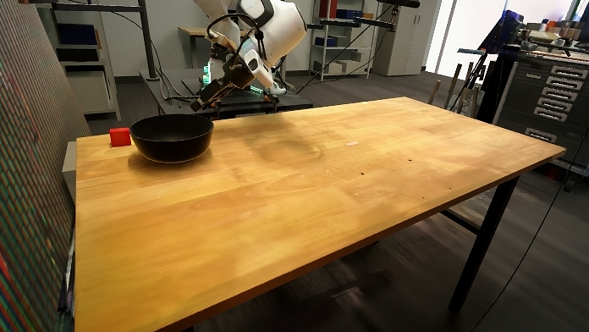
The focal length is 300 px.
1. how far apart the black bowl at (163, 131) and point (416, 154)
63.3 centimetres.
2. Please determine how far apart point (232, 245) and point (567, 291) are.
165.9 centimetres.
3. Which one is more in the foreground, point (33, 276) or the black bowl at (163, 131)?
The black bowl at (163, 131).
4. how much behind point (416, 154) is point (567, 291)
57.3 centimetres.
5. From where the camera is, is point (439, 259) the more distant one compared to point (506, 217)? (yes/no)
No.
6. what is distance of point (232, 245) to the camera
44.3 centimetres.
